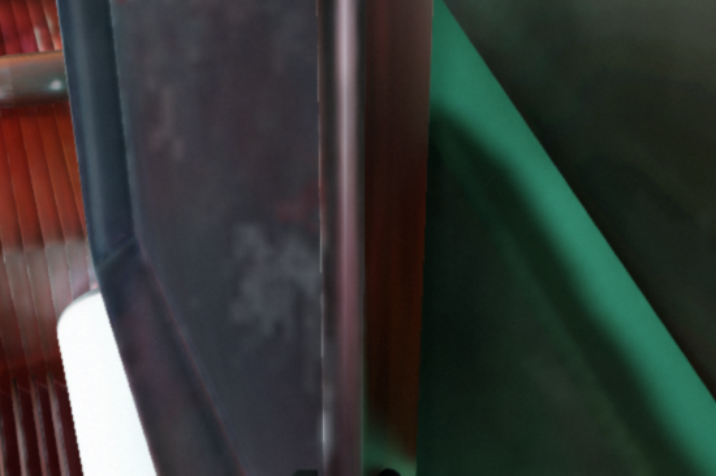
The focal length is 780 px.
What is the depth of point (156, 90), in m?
0.26
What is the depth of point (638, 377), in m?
0.09
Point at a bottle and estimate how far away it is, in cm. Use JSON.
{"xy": [0, 91], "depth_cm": 46.6}
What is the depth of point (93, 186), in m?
0.38
